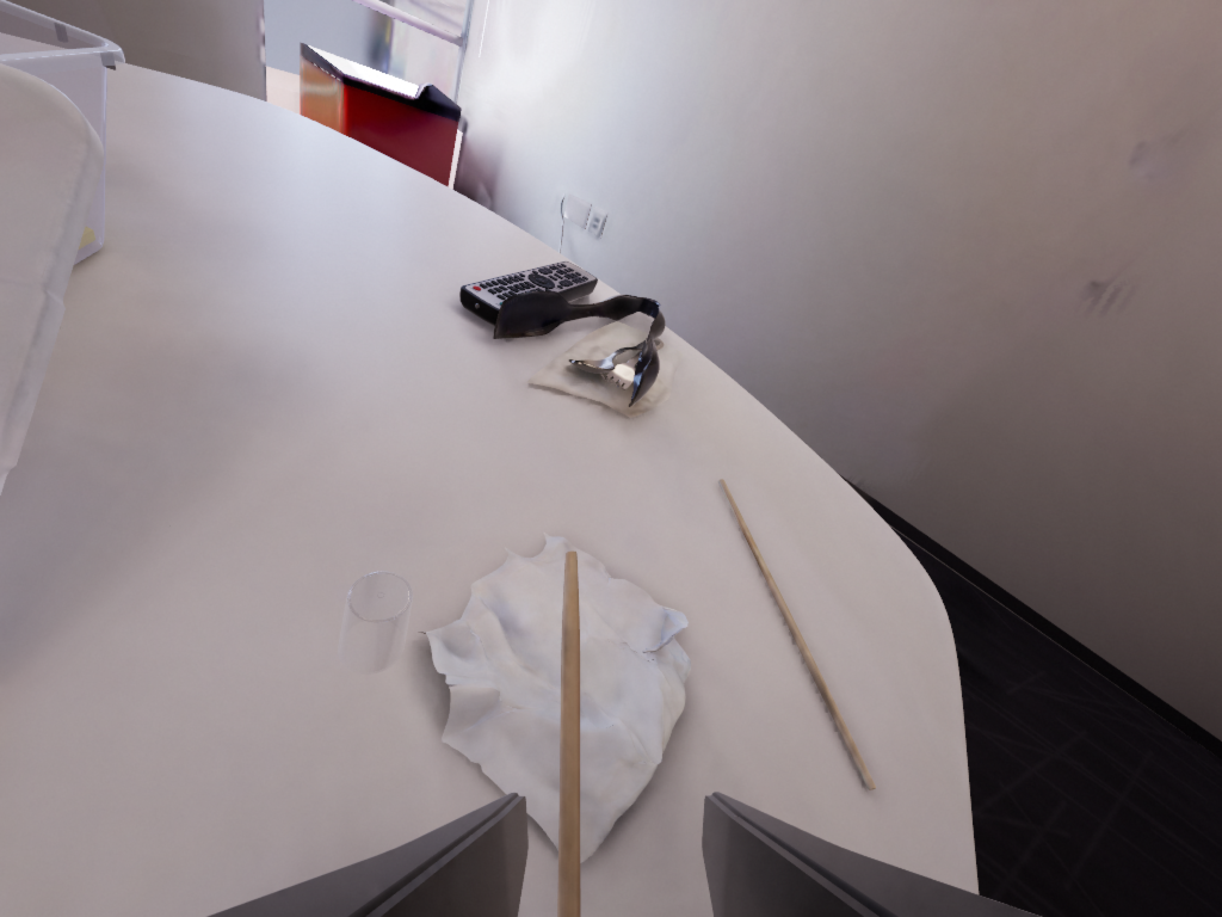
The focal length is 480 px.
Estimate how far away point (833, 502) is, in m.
0.439
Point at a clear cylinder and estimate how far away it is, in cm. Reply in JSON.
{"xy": [378, 613], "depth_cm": 16.9}
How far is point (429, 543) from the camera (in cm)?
24.2
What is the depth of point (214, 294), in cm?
32.5
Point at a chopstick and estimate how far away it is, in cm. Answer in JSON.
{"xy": [567, 888], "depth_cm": 10.3}
